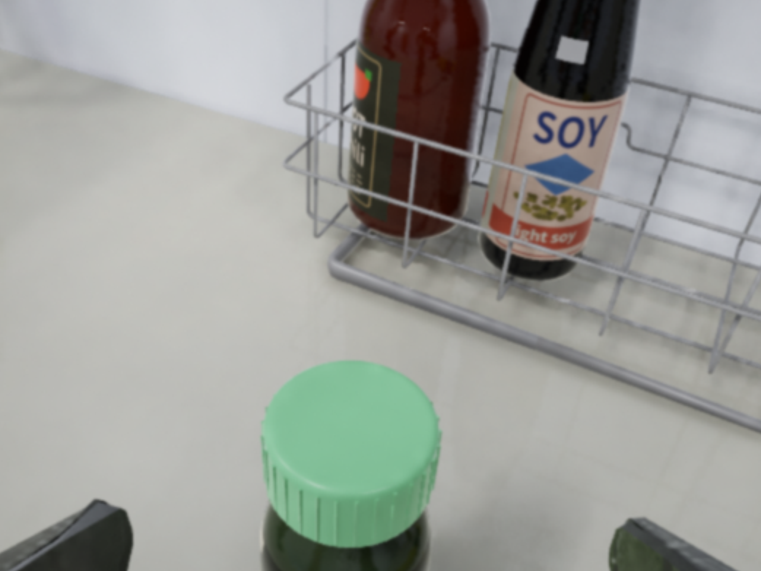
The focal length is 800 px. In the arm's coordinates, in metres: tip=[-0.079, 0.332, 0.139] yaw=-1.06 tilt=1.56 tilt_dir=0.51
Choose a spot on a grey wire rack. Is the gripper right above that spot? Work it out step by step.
Grey wire rack: pixel (539, 343)
Where the gripper would land: below the image
Offset right in the image: about 0.077 m
Offset up in the image: about 0.170 m
Image right, in the arm's axes = (cos(yaw), sin(yaw)) = (cos(-1.06), sin(-1.06)) = (0.489, -0.872)
Image up, in the arm's axes = (-sin(yaw), cos(yaw)) = (0.872, 0.489)
Move = offset right * image right + offset up * image up = 0.077 * (0.489, -0.872) + 0.170 * (0.872, 0.489) = (0.186, 0.016) m
New position = tip + move = (-0.079, 0.332) + (0.186, 0.016) = (0.107, 0.348) m
Distance to move = sqrt(0.186^2 + 0.016^2) = 0.187 m
Lined up (within 0.02 m)? 0.187 >= 0.02, so no
